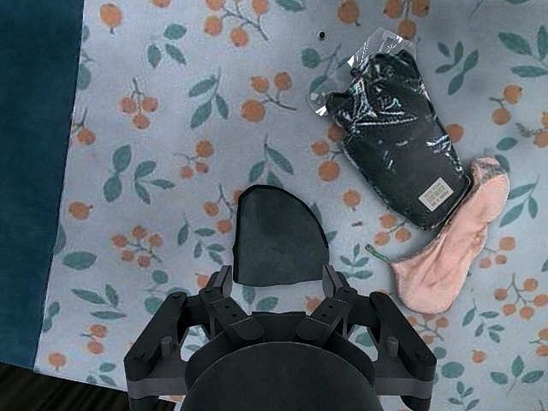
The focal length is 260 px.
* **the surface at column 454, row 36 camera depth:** 31 cm
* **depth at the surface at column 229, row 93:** 32 cm
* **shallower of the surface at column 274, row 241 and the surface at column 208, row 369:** The surface at column 208, row 369
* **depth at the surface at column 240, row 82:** 32 cm
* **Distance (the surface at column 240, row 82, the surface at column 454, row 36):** 26 cm
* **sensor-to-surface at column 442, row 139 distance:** 32 cm
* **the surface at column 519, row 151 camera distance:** 33 cm
